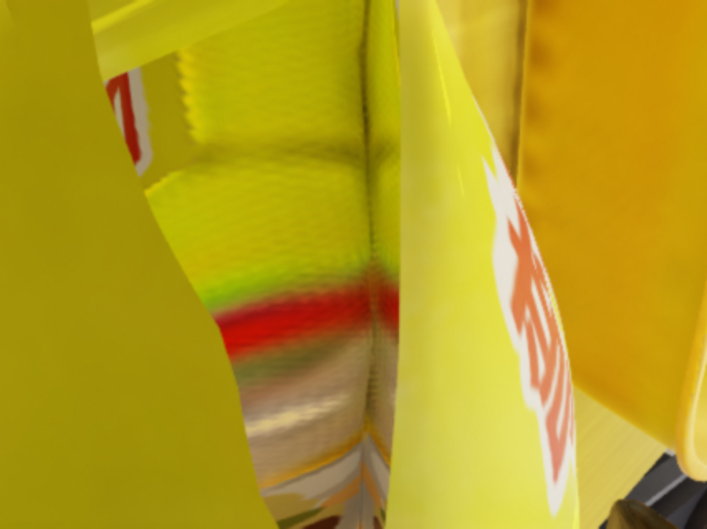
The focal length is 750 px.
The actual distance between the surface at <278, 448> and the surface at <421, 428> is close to 12.5 centimeters.
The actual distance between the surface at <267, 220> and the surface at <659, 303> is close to 9.9 centimeters.
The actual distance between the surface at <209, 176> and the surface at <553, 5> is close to 9.8 centimeters.
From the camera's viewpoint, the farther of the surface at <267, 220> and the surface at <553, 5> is the surface at <553, 5>.
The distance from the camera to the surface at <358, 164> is 13.2 centimeters.
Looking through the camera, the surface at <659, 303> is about 17.4 centimeters away.
